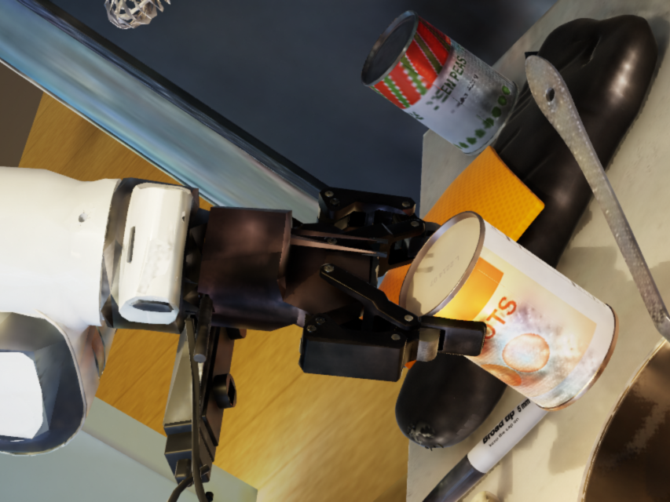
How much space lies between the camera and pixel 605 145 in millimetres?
1347

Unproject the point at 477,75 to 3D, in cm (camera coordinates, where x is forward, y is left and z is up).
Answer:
(154.8, -12.0, 14.7)

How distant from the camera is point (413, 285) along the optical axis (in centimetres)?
110.3

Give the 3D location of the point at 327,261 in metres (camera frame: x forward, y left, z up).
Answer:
(1.081, 0.004, -0.006)

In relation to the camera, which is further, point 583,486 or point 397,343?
point 397,343

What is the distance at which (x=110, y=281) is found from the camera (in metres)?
1.05

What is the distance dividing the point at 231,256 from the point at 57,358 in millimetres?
121

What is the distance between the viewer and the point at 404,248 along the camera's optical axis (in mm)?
1125

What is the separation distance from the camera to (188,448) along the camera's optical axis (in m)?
1.07

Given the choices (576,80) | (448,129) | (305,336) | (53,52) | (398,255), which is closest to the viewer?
(305,336)

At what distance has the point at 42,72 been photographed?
171.9 centimetres

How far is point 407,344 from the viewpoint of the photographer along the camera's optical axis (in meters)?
1.04

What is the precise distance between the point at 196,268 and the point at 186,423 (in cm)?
9.2

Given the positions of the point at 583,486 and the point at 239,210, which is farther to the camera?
the point at 239,210

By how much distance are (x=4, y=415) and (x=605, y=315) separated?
0.36 meters

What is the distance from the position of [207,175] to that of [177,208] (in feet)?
2.54

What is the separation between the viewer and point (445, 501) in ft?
4.16
